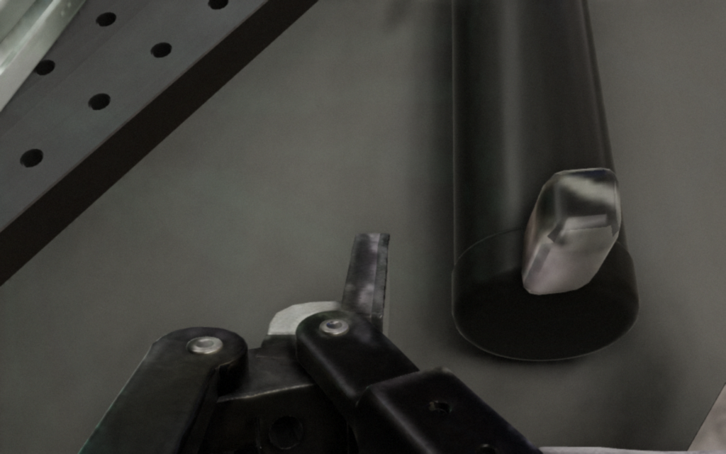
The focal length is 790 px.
Tell me which of the surface at <593, 25> and the black cylinder at <537, 89> sits nearer to the lens. -> the black cylinder at <537, 89>
Estimate depth: the surface at <433, 273>. -> 20.8 centimetres
If you measured straight from the surface at <691, 21> to the surface at <611, 316> with a ruler, what would you get? -> 12.9 centimetres
What's the distance to the surface at <444, 274> from the camera position? -> 20.8 centimetres
Tell me the distance between the surface at <101, 218> and the black cylinder at <537, 89>. -> 12.6 centimetres
